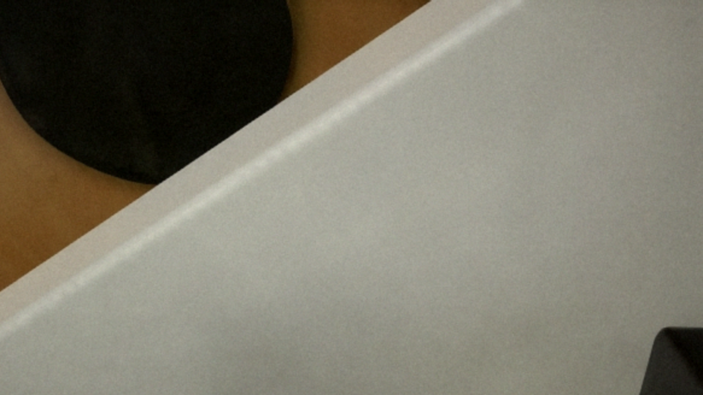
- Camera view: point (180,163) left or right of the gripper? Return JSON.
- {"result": "left"}
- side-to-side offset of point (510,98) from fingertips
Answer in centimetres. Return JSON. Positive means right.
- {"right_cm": 6.1}
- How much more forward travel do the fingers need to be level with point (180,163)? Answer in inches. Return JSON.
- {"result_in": 12.7}
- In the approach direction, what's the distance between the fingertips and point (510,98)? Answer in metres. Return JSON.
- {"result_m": 0.157}
